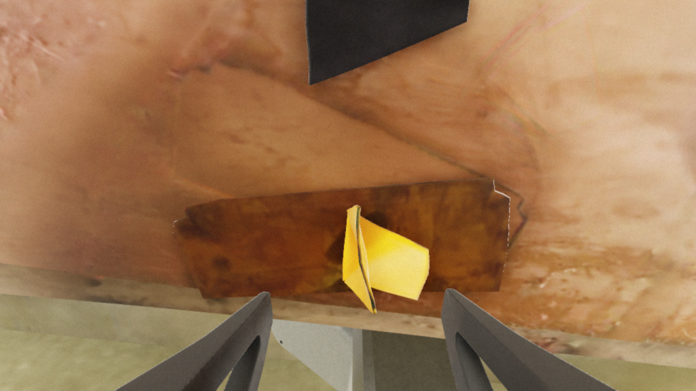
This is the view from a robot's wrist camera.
[INFO] wrist image vertical delta from the gripper's centerline to the creased yellow scrap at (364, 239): Up by 0.005 m.
[INFO] point (423, 13) gripper-relative location: Right by 0.024 m; up by 0.102 m; forward by 0.043 m.
[INFO] the creased yellow scrap left/right from fingers: Right by 0.004 m.
[INFO] distance from fingertips to point (327, 123): 0.076 m.
[INFO] end effector approach distance the creased yellow scrap: 0.036 m.
[INFO] fingertip distance (point (439, 180)): 0.068 m.
